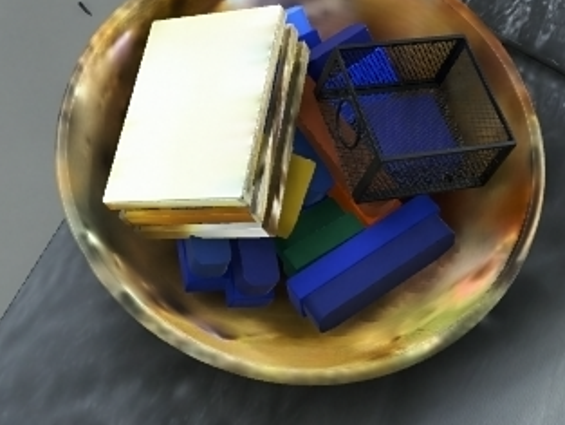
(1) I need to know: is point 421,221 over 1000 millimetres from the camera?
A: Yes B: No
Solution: B
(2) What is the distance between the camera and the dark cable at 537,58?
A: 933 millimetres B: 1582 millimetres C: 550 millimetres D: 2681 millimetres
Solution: A
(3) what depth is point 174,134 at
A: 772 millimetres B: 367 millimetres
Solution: A
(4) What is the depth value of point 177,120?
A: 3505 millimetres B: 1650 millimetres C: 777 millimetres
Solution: C
